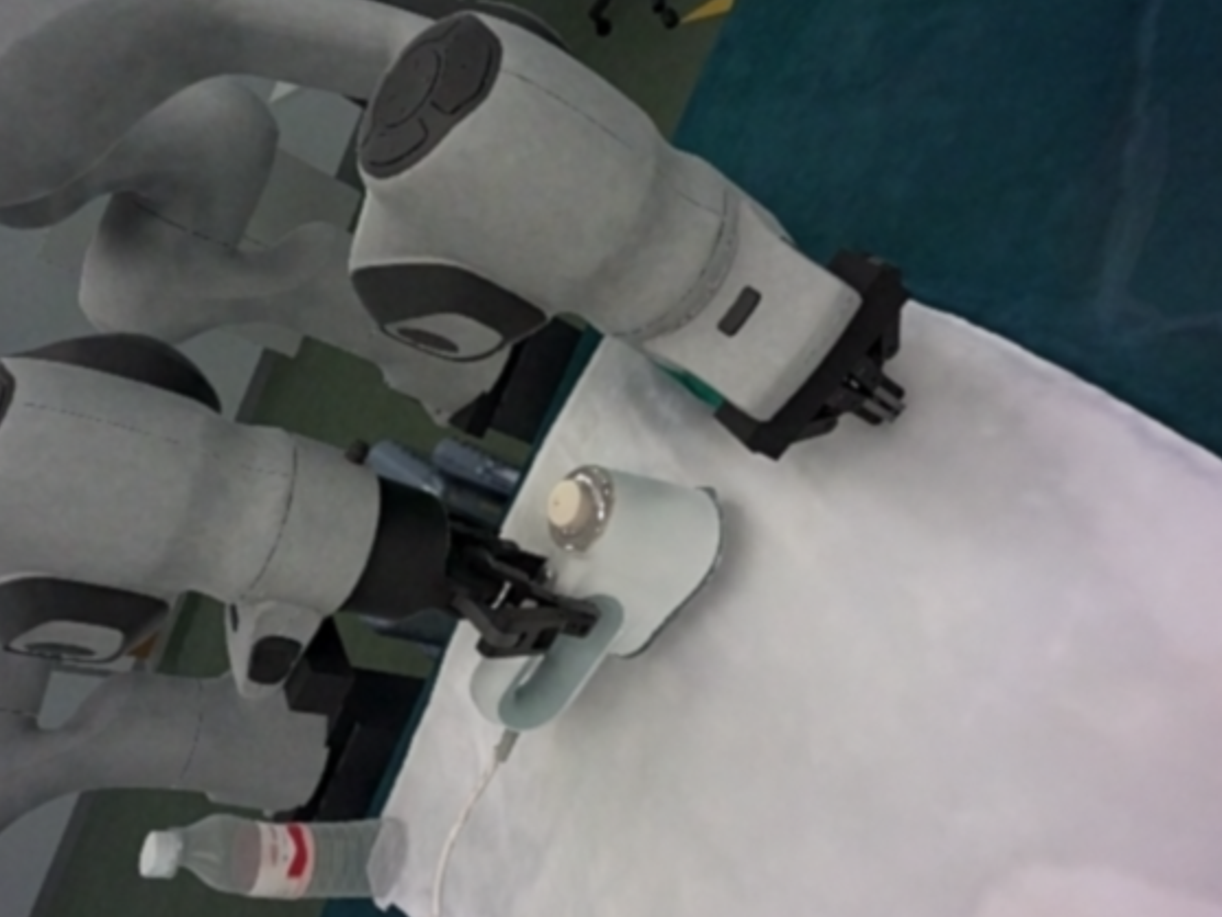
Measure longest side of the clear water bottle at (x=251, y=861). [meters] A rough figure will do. 0.19 metres.
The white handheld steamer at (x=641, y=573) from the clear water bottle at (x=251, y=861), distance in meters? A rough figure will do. 0.40 metres.
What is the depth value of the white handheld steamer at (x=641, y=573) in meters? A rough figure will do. 0.49 metres.
